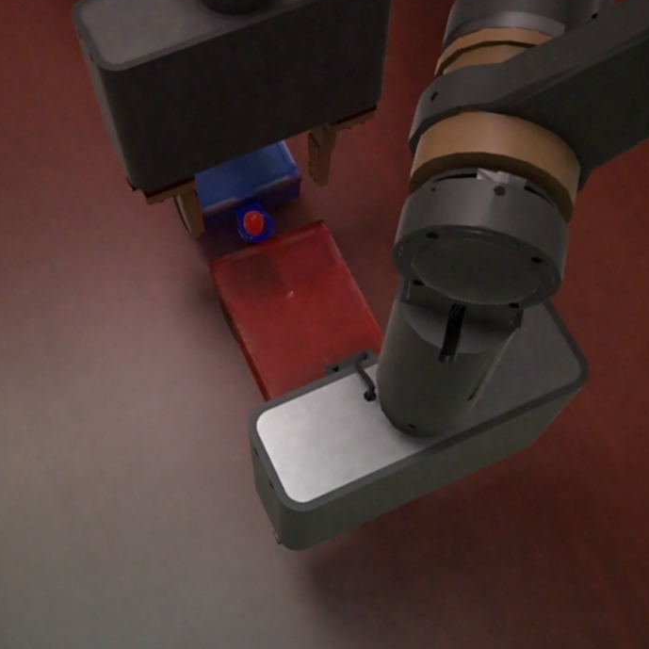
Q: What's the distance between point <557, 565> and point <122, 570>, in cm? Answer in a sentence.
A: The actual distance between point <557, 565> and point <122, 570> is close to 24.4 cm.
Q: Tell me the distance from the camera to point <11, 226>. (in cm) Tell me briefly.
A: From the lens, point <11, 226> is about 67.0 cm away.
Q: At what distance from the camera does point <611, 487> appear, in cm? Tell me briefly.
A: The scene depth at point <611, 487> is 62.0 cm.
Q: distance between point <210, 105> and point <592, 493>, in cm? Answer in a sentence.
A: The segment joining point <210, 105> and point <592, 493> has a length of 31.6 cm.
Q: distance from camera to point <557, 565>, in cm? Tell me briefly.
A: The range from the camera to point <557, 565> is 60.1 cm.
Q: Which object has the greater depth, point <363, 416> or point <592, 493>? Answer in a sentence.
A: Comparing point <363, 416> with point <592, 493>, the object at greater depth is point <592, 493>.
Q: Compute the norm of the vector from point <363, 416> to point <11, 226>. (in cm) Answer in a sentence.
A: The real-world distance between point <363, 416> and point <11, 226> is approximately 33.3 cm.
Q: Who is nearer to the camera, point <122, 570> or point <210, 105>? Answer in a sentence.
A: Comparing how far point <122, 570> and point <210, 105> are from the camera, the nearer is point <210, 105>.
